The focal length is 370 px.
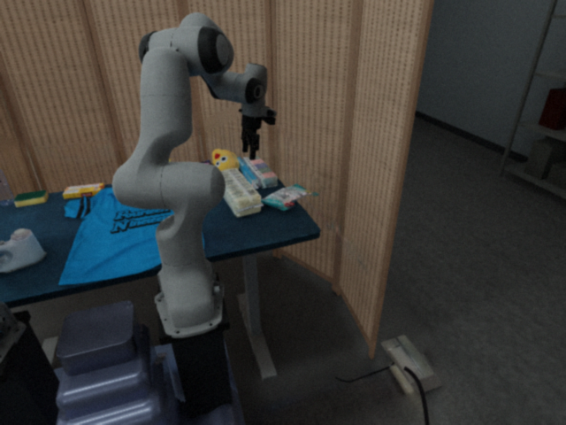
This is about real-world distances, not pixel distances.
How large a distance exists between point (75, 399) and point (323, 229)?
1.451m

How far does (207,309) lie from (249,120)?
0.733 meters

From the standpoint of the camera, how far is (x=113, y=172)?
235.1 cm

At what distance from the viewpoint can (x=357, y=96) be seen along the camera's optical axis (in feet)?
5.121

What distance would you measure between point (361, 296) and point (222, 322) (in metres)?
1.048

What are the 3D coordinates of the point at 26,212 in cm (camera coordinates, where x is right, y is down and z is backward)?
(-101.4, 0.2, -145.5)

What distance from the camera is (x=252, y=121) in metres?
1.361

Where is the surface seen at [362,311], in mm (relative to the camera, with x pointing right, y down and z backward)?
(392, 489, -1829)

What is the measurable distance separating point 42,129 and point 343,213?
1.790 m

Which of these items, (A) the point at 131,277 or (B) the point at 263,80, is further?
(B) the point at 263,80

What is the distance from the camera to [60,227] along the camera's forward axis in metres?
1.357

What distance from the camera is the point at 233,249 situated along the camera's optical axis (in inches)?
48.42

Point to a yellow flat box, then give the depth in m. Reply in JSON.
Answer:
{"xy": [68, 194], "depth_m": 1.545}

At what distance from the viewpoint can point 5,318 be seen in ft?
2.870

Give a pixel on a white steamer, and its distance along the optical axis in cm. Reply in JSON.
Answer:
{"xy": [24, 246], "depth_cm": 114.2}

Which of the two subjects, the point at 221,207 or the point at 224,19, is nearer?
the point at 221,207

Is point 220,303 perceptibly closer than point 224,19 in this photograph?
Yes

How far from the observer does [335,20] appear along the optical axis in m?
1.536

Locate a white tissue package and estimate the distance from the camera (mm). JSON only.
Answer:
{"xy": [247, 197], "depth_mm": 1392}

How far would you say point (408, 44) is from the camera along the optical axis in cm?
115.6
